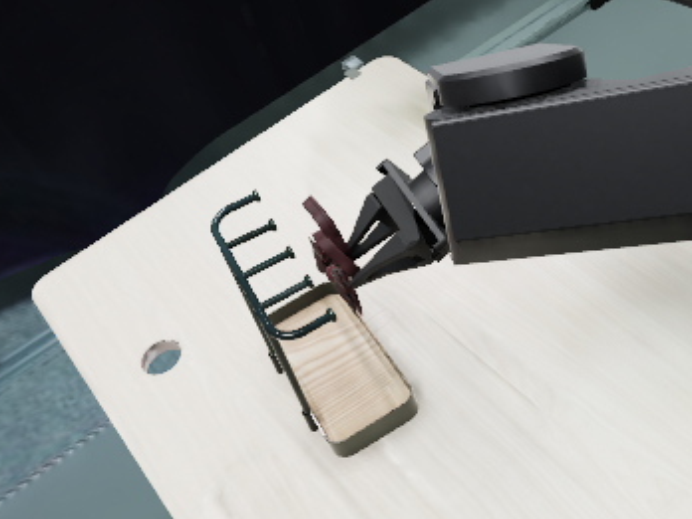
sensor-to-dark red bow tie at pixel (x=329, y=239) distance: 0.81 m.
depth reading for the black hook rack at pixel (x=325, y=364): 0.96 m.
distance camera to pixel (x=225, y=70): 2.08 m.
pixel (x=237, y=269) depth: 0.82 m.
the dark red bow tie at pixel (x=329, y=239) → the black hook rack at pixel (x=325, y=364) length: 0.20 m.
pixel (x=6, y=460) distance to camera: 1.90 m.
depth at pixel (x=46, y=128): 1.91 m.
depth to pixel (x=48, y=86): 1.90 m.
